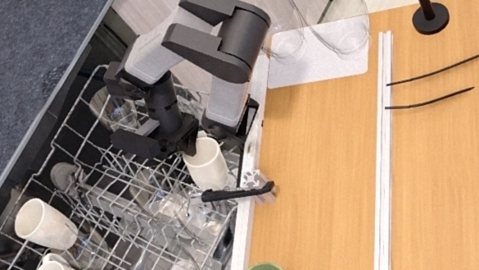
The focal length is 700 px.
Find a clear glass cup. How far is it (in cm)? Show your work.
Position in the image: (87, 241)
Endpoints: (66, 265), (99, 232)
Apparent size = √((99 − 66)² + (265 − 232)²) = 47 px
Real size ≈ 9.1 cm
Distance from the camera = focal length × real size / apparent size = 700 × 9.1 / 47 = 135.5 cm
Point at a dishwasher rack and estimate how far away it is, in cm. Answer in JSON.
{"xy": [73, 186], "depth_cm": 156.4}
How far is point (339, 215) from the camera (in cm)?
105.1
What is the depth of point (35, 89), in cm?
139.1
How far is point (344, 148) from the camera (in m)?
1.098
